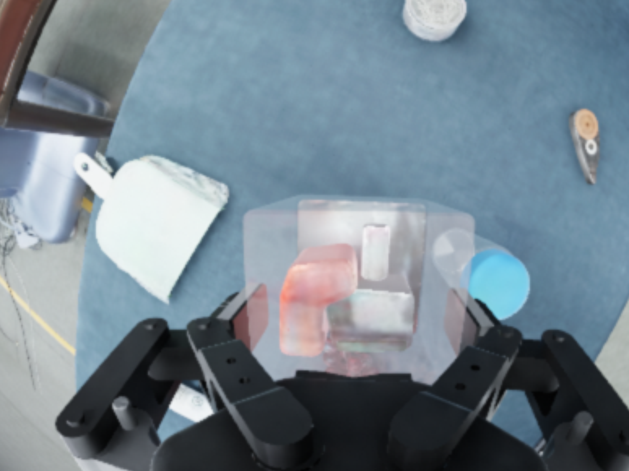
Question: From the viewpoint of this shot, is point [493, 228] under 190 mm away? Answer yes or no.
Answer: No

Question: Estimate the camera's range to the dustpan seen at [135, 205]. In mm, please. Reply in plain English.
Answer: The distance between the lens and the dustpan seen at [135, 205] is 331 mm.

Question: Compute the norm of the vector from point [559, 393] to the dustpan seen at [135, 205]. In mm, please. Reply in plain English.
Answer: Taking depth into account, point [559, 393] and the dustpan seen at [135, 205] are 379 mm apart.

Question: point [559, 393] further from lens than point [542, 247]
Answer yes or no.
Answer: No

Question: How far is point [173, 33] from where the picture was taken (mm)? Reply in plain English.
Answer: From the viewpoint of this photo, point [173, 33] is 326 mm away.

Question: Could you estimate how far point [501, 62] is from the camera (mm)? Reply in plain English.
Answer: In camera coordinates, point [501, 62] has a depth of 284 mm.

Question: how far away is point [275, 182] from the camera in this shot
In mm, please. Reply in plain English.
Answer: The depth at point [275, 182] is 339 mm.

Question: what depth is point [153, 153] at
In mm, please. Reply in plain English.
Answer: The depth at point [153, 153] is 353 mm.

